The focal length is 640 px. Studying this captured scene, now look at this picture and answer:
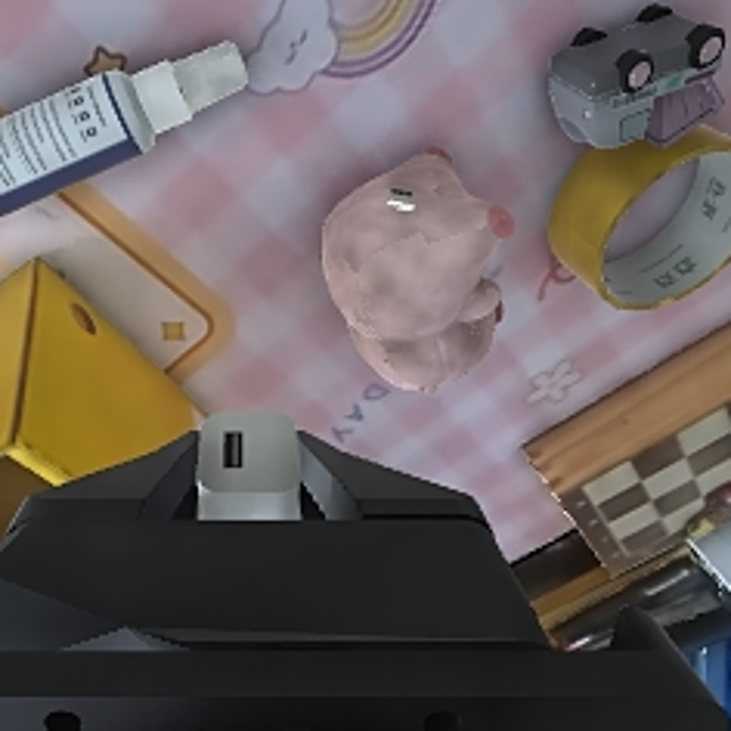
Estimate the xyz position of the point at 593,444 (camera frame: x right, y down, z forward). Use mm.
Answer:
(136, 48, 447)

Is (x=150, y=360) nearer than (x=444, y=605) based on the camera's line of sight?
No

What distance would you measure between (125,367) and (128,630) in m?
0.22

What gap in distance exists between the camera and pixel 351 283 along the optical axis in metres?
0.26

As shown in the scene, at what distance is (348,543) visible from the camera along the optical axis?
0.09m

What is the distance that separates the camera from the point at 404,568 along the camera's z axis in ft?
0.28

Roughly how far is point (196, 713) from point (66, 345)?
0.21 m

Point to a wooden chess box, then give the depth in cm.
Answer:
(689, 413), 43.2 cm

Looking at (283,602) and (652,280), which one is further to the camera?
(652,280)

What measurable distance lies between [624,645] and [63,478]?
0.554 ft

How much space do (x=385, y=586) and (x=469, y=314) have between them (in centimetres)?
19.6

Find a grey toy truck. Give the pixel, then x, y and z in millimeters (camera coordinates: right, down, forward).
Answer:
(652, 88), at (108, -112, 277)

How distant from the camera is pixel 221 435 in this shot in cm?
16.3

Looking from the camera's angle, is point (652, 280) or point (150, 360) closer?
point (150, 360)

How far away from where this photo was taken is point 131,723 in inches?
2.56

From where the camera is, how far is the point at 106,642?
0.263 ft

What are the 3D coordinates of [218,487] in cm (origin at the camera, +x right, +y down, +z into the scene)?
(-3.8, 2.9, 15.1)

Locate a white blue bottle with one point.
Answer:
(57, 159)

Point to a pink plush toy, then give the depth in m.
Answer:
[398,277], 0.252 m

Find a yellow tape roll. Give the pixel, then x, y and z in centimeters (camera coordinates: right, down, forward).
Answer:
(580, 246), at (9.6, -5.9, 33.0)

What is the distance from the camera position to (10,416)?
0.19 m

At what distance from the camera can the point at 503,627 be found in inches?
3.08
